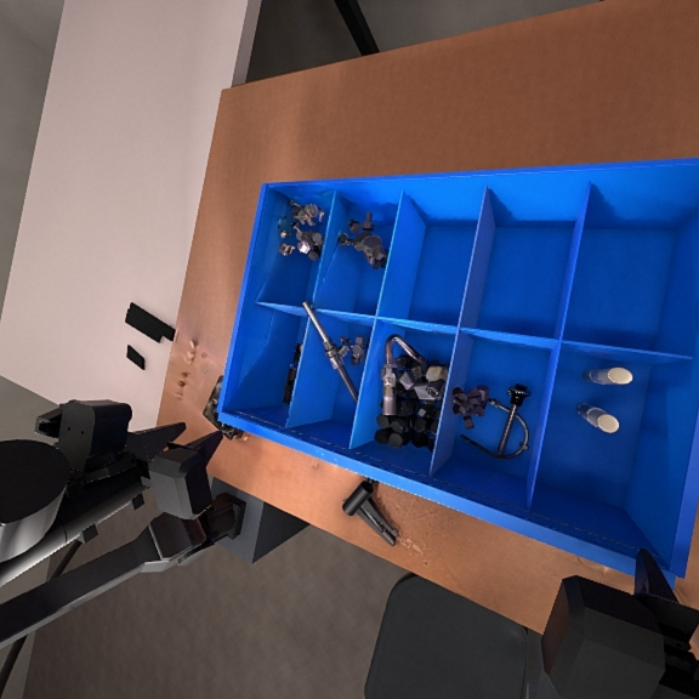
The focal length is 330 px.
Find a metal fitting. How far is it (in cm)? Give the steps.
Pixel: (433, 379)
Edge pixels: (420, 399), (426, 364)
Span in the image = √((426 - 420)² + (399 - 364)²) = 36 px
Actual span ≈ 4.7 cm
Depth = focal length · actual span / span in the image = 330 · 4.7 / 36 = 43.1 cm
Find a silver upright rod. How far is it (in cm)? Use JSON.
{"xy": [611, 424], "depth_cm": 29.3}
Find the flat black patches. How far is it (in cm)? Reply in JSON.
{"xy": [143, 319], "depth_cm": 79.2}
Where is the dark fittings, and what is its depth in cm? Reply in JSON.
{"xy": [475, 403], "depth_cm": 39.4}
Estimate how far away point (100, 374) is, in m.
0.862
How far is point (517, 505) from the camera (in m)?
0.335
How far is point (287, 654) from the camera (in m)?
1.403
